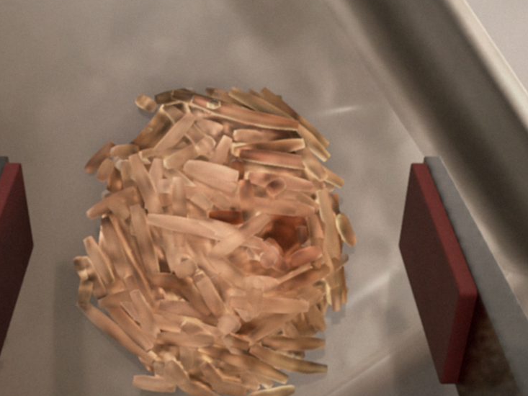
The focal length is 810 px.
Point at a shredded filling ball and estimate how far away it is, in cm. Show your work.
Location: (241, 263)
Endpoints: (100, 233), (347, 262)
Size in pixels = sqrt((347 - 100)**2 + (262 - 233)**2) = 249 px
True size ~ 6.4 cm
Depth = focal length * true size / size in pixels = 810 * 6.4 / 249 = 20.8 cm
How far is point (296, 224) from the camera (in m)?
0.202
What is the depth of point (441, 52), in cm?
21.7
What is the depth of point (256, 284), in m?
0.184
